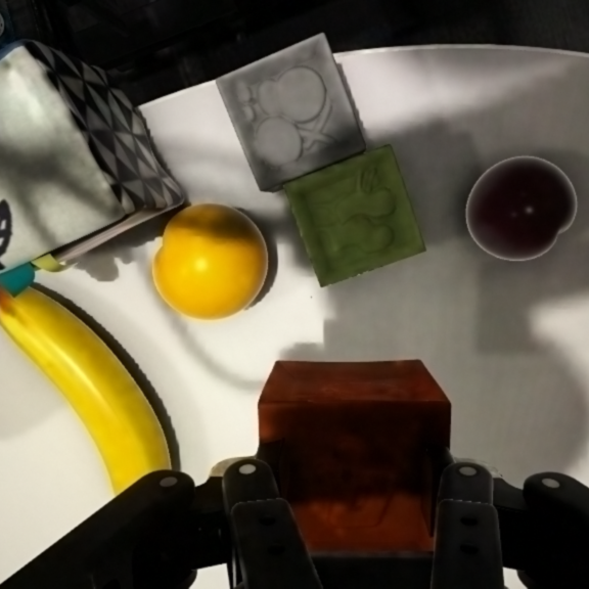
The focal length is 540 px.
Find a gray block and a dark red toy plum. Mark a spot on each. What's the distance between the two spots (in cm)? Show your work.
Gray block: at (302, 111), depth ≈ 24.7 cm
Dark red toy plum: at (519, 221), depth ≈ 26.1 cm
Gap across the image ≈ 11.5 cm
Depth gap = 26.1 - 24.7 = 1.4 cm
Straight-line distance = √(gap across the image² + depth gap²) = √(11.5² + 1.4²) = 11.6 cm
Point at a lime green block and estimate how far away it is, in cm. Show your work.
Pixel: (334, 223)
Opposite edges: (300, 235), (408, 197)
Apparent size = √((408 - 300)² + (235 - 197)²) = 114 px
Actual size ≈ 5.4 cm
Depth = focal length · actual size / apparent size = 540 · 5.4 / 114 = 25.6 cm
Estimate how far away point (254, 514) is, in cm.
10.8
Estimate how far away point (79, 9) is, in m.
0.984
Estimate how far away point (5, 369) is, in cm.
32.8
